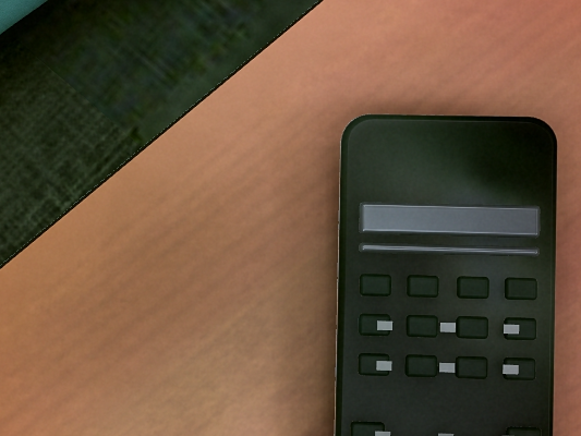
Question: How far is pixel 318,426 from pixel 111,178, in cm? Round it.
Answer: 7 centimeters

Question: Let me know the depth of the black remote control at 449,325. Answer in cm. Round it.
Answer: 15 centimeters

Question: Between the black remote control at 449,325 and pixel 359,355, what's the distance, in cm? Round it.
Answer: 2 centimeters

Question: how far away is pixel 37,194 from pixel 293,76
Answer in cm. Round it.
Answer: 51 centimeters

Question: How far from the camera would you say pixel 318,426 is, in cm? Round it.
Answer: 17 centimeters

Question: Estimate depth: pixel 293,76. Answer in cm. Round it.
Answer: 17 centimeters

Question: Pixel 298,288 nearer to the lens than pixel 37,194?
Answer: yes

